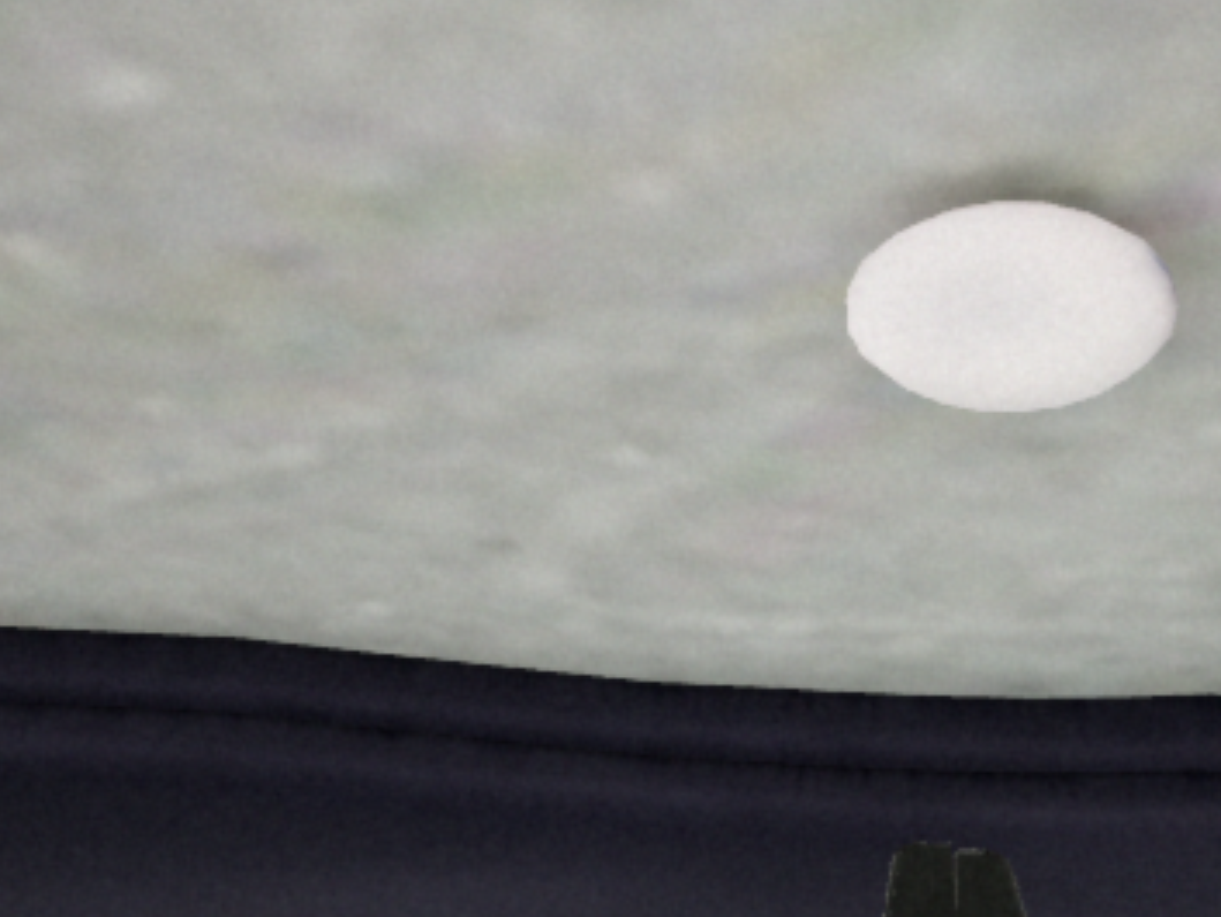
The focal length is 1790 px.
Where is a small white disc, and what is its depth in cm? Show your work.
Pixel: (1087, 302)
Edge pixels: (847, 306), (1178, 306)
Size in the image = 1178 - 847 = 331 px
Real size ≈ 2.1 cm
Depth = focal length · real size / size in the image = 1790 · 2.1 / 331 = 11.4 cm
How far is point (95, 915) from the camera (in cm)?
21.5
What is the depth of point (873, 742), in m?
0.17
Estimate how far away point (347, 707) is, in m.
0.17
